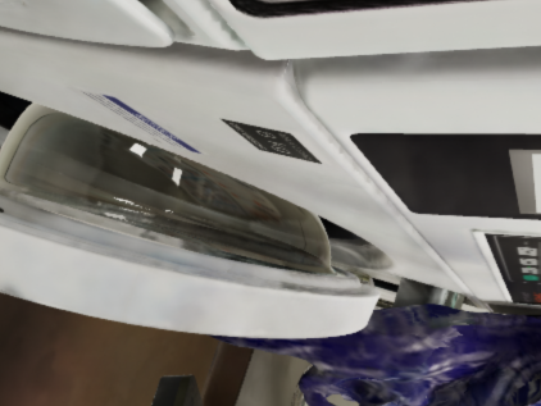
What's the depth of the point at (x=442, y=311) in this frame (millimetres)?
Approximately 635 mm

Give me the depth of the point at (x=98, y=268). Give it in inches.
Approximately 15.0 in

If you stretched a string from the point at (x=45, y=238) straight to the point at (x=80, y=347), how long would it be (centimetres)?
Approximately 107.7 cm

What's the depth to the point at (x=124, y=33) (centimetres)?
Approximately 17.5 cm

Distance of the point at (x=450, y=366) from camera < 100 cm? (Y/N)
Y

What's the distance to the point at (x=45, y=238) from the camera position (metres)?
Approximately 0.383 m

